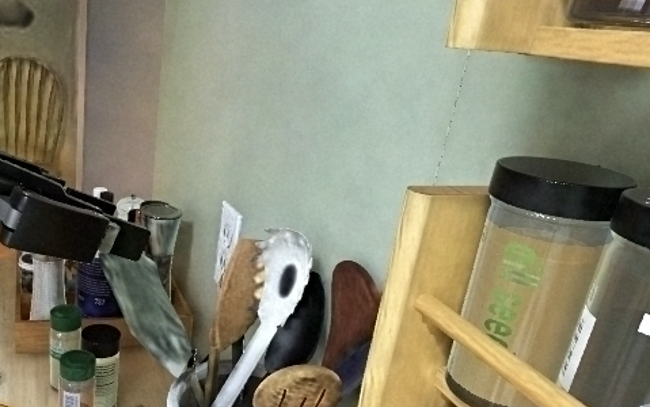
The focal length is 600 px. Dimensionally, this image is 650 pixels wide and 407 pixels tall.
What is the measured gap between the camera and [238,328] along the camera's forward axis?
1.770 ft

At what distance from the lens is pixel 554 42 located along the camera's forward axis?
0.26m

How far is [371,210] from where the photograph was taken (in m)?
0.49

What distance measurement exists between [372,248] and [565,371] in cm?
24.4

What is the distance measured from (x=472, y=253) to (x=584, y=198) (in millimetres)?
60

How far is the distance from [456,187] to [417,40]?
0.18 m

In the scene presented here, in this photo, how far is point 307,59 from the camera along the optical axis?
23.13 inches

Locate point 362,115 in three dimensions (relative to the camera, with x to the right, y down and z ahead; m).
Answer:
(0.025, -0.067, 0.501)

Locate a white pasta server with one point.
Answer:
(280, 299)

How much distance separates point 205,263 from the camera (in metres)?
0.86

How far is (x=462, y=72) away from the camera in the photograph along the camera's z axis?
15.96 inches

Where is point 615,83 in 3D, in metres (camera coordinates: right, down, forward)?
(0.125, -0.052, 0.318)

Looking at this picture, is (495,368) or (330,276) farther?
(330,276)

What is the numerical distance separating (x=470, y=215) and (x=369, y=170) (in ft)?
0.69

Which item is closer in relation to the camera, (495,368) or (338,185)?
(495,368)

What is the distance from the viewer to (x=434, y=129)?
16.74 inches

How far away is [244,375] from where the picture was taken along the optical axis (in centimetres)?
51.8

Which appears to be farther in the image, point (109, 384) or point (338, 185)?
point (109, 384)
